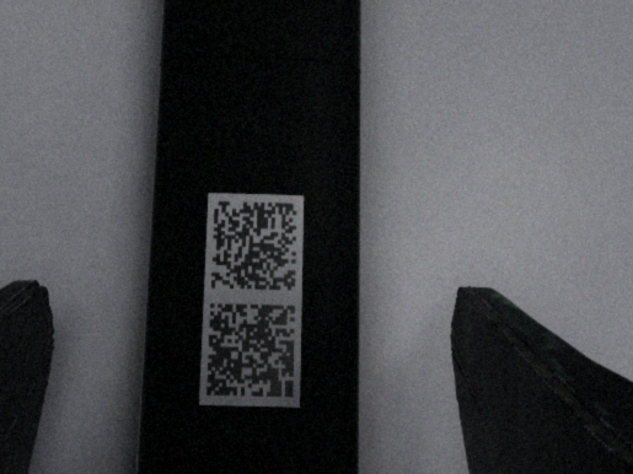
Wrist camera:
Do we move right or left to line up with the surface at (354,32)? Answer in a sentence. Relative to the end effector, the surface at (354,32) falls on the right.
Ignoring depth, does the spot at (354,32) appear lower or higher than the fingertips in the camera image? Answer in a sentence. The spot at (354,32) is higher in the camera image.
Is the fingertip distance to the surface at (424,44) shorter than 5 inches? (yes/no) Yes
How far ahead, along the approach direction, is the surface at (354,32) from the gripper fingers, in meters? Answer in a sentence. In the pointing direction, the distance still to close between the jaws and the surface at (354,32) is 0.06 meters.
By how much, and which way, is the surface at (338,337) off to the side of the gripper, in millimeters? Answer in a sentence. The lateral shift required before the jaws line up with the surface at (338,337) is 14 millimeters to the right.
